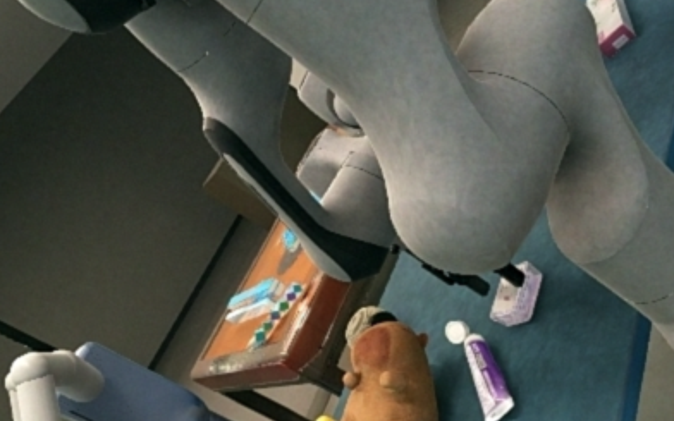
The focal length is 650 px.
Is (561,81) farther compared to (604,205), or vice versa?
(604,205)

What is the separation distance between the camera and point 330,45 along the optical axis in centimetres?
42.6

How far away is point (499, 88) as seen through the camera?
0.442 meters

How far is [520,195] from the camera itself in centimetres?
42.6

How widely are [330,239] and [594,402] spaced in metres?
0.346

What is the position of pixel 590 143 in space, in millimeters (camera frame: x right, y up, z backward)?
(197, 52, -486)

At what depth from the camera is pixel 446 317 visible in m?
1.103

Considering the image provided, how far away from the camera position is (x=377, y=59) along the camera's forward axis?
0.422 m

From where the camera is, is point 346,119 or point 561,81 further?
point 346,119

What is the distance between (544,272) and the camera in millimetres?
925

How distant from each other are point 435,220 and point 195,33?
0.956 feet

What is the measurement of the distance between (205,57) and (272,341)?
4.730 feet

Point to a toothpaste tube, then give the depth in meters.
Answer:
[489, 396], 0.838 meters

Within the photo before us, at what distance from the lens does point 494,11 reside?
1.611ft

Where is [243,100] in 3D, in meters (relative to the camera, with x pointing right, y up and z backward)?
(-0.086, 0.103, -0.617)

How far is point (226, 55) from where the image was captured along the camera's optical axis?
1.952 feet

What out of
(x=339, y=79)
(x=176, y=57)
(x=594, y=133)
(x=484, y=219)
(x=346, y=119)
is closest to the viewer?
(x=484, y=219)

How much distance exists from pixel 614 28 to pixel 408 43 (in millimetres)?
827
